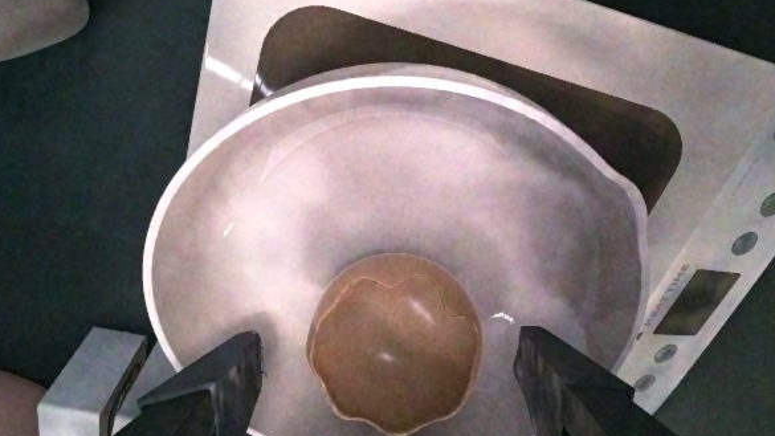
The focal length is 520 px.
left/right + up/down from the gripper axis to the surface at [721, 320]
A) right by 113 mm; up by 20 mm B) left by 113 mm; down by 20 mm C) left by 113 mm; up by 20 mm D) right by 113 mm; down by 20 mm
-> D)
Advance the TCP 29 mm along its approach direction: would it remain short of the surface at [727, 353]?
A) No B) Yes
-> B)
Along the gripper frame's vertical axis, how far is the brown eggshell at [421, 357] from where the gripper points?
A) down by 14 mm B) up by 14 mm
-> A)
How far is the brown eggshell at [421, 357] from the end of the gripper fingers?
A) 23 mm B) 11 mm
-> A)
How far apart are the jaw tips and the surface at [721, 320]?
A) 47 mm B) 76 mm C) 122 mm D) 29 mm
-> C)
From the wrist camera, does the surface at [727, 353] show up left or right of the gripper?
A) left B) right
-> B)
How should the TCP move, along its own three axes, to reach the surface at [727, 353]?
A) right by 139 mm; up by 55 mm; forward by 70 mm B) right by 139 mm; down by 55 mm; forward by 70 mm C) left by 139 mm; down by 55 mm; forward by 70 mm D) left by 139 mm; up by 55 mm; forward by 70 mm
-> B)
